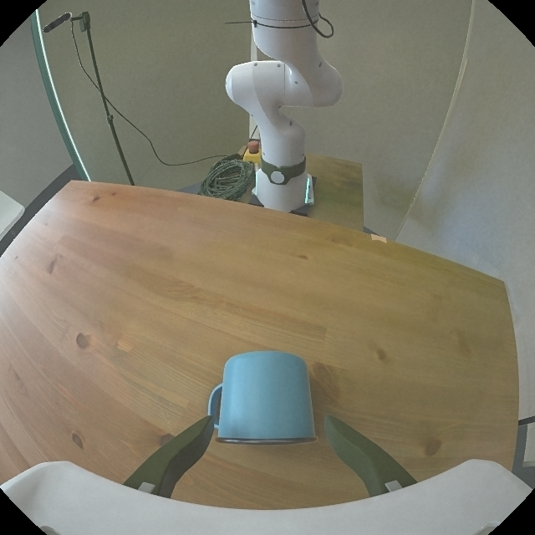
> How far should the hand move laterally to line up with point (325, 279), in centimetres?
8.0 cm right
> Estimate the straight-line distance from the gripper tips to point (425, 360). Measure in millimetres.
228 mm
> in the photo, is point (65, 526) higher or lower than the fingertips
lower
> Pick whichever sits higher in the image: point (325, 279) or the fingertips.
point (325, 279)
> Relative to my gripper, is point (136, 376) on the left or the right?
left
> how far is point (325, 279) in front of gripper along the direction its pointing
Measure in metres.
0.160 m
